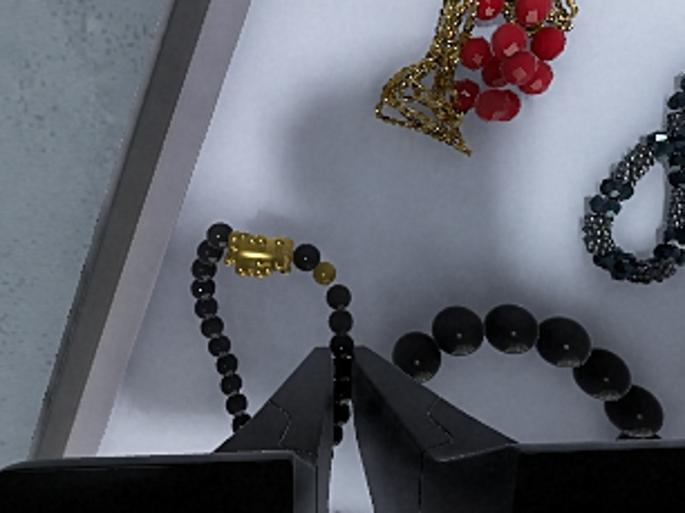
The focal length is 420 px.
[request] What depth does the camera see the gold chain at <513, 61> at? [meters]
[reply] The range from the camera to the gold chain at <513, 61> is 0.106 meters.
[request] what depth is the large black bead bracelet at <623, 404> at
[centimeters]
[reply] The large black bead bracelet at <623, 404> is at a depth of 13.4 centimeters.
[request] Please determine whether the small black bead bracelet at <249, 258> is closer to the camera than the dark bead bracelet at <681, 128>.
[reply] Yep
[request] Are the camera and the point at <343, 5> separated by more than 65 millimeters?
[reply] Yep
